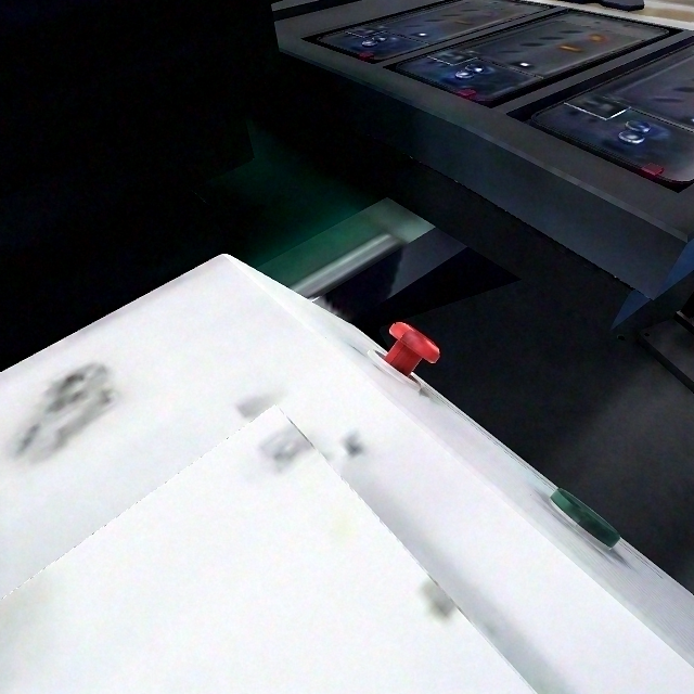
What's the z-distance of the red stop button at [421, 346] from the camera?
0.164 m.
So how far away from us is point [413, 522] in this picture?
0.100 m.
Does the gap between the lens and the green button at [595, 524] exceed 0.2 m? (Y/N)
N.
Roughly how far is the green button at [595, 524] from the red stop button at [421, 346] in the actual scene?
0.076 m.
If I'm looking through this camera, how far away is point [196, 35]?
0.211 m.
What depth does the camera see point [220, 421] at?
0.123 m.
